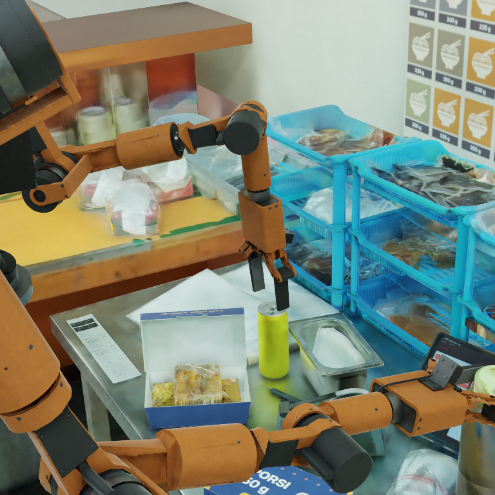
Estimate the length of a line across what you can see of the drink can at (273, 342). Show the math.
True size ~ 13.6 cm
Edges: (272, 301), (274, 378)
Size in the image = sqrt((274 - 272)**2 + (378 - 301)**2) = 77 px
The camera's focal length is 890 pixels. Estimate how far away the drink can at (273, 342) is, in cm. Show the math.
Depth = focal length * true size / size in the image = 890 * 13.6 / 77 = 157.2 cm
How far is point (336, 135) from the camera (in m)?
1.835
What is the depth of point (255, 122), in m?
1.287
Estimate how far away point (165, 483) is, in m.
0.862
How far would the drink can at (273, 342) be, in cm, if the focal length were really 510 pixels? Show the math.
Depth = focal length * true size / size in the image = 510 * 13.6 / 77 = 90.1 cm
